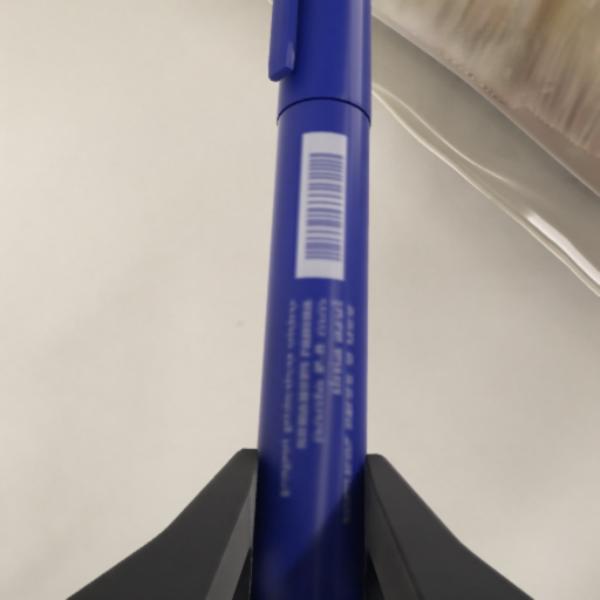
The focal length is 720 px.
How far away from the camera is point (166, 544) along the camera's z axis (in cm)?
7.3

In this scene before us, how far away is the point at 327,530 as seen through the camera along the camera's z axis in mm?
99

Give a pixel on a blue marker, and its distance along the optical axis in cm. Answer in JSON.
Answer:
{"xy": [335, 226], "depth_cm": 11.4}

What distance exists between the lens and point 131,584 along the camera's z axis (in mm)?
65

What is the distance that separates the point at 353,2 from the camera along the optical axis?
12.9 centimetres

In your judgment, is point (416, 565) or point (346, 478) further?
point (346, 478)

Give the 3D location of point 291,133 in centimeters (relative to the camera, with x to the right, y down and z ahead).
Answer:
(-0.1, -2.8, 12.2)

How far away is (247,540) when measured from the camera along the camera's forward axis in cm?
9.3

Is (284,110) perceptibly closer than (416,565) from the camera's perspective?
No

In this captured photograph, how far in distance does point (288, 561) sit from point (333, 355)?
0.030 m

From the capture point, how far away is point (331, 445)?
0.102m

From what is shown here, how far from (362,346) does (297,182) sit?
0.029 metres

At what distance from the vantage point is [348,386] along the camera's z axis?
0.107 metres

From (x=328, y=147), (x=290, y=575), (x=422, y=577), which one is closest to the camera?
(x=422, y=577)

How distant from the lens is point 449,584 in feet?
0.220

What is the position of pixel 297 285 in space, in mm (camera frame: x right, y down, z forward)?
(0, -2, 111)
